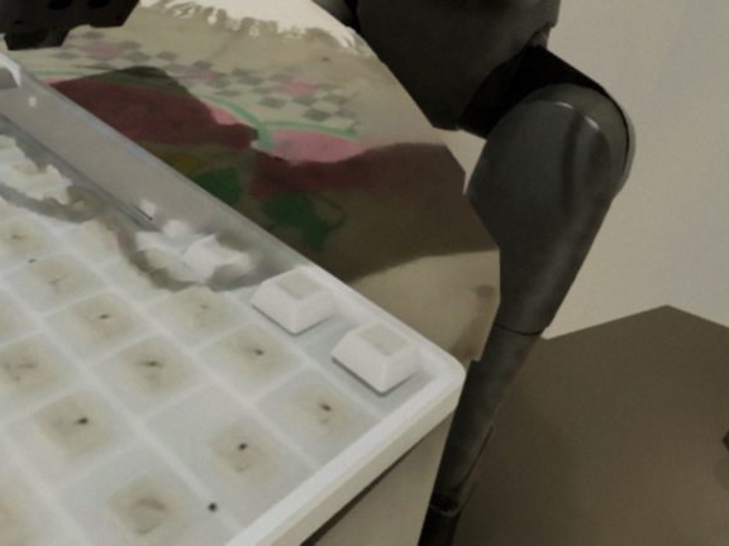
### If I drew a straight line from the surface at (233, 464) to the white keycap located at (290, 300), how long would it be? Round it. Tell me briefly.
approx 5 centimetres

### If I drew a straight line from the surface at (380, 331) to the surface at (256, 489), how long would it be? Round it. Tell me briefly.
approx 5 centimetres

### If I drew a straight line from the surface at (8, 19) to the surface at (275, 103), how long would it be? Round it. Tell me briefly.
approx 12 centimetres

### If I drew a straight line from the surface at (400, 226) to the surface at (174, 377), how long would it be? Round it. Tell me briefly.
approx 10 centimetres

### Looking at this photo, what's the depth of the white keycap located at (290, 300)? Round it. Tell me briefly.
Estimated at 15 centimetres.

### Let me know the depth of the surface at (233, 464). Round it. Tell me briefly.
Approximately 11 centimetres.

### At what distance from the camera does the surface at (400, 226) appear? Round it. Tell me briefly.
Its depth is about 21 centimetres.

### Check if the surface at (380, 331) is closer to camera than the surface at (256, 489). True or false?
False.

